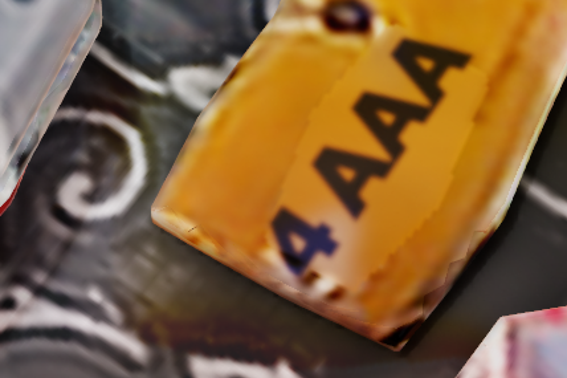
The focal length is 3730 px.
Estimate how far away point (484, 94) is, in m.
0.55
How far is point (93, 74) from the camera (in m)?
0.56
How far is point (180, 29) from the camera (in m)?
0.56
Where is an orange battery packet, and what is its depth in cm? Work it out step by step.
Location: (363, 236)
Edge pixels: (249, 48), (516, 188)
Size in the image = sqrt((516 - 249)^2 + (188 - 48)^2) = 301 px
Actual size ≈ 4.5 cm
Depth = focal length * actual size / size in the image = 3730 * 4.5 / 301 = 55.8 cm
